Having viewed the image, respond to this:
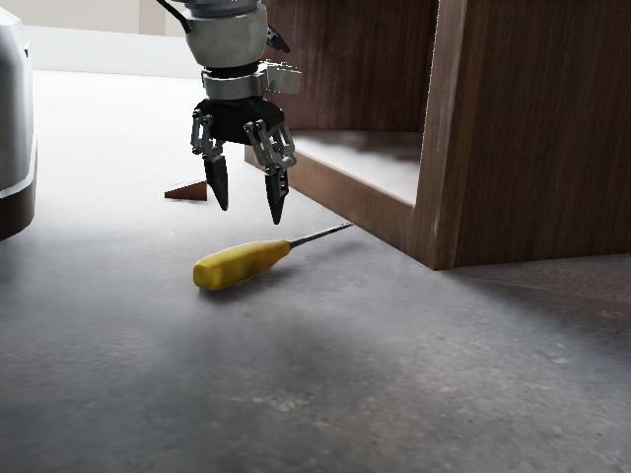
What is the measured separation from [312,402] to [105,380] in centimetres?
15.1

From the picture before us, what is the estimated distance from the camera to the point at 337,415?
49.9 cm

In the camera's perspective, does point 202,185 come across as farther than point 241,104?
Yes

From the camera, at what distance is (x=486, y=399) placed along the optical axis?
540 mm

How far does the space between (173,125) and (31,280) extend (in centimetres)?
108.0

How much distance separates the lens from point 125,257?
0.781 m

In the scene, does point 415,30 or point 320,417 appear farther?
point 415,30

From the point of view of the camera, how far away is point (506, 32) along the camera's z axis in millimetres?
775

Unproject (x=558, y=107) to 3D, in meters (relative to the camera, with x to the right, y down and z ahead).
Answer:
(0.289, -0.153, 0.839)

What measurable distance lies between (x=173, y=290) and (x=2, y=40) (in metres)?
0.278

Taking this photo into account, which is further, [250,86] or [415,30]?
[415,30]

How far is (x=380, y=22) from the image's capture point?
141.3cm

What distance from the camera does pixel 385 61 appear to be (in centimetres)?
144.5

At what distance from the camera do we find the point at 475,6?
0.748 metres

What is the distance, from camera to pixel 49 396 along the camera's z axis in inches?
19.12

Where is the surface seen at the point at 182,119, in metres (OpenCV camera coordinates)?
(-0.344, -0.303, 1.832)

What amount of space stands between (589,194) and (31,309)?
26.50 inches
